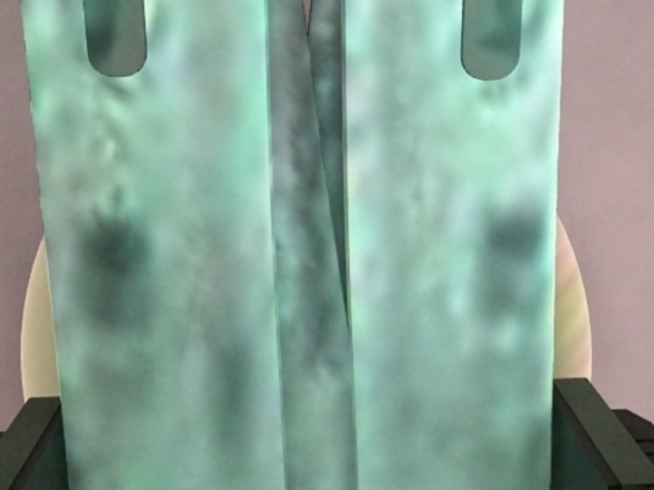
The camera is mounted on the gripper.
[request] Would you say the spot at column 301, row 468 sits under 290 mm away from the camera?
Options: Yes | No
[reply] Yes
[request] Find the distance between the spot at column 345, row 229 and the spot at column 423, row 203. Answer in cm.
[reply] 1.1 cm
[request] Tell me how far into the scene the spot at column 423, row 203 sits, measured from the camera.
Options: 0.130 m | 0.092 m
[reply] 0.130 m
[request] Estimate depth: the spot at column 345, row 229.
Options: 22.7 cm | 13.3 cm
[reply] 13.3 cm
